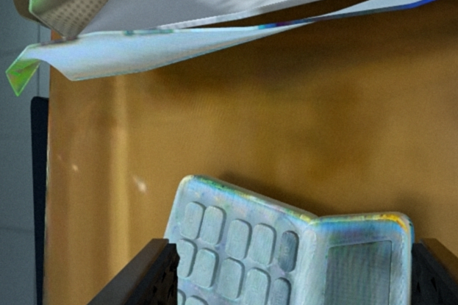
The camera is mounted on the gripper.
Question: For the gripper to line up with the spot at pixel (62, 142), what vertical move in the gripper frame is needed, in centimeters?
Answer: up by 1.0

Question: am i left of the spot at pixel (62, 142)
(Y/N)
Answer: N

